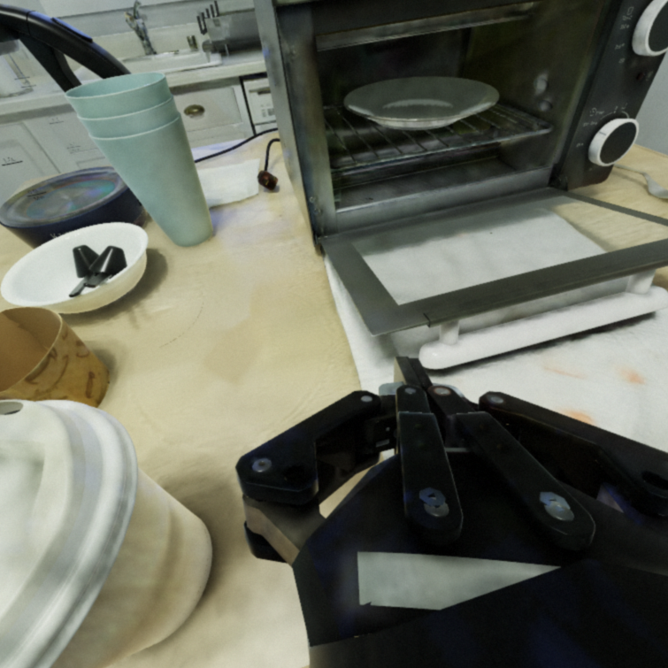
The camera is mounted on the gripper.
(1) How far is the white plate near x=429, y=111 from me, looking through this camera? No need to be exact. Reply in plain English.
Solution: 14 inches from the camera.
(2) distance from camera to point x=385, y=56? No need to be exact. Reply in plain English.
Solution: I'd estimate 17 inches.
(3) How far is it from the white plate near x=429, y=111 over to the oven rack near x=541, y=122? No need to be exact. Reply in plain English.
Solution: They're about 5 inches apart.
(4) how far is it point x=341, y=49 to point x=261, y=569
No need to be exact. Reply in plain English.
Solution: 22 inches or so.
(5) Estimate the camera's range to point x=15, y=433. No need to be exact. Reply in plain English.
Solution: Depth: 4 inches.
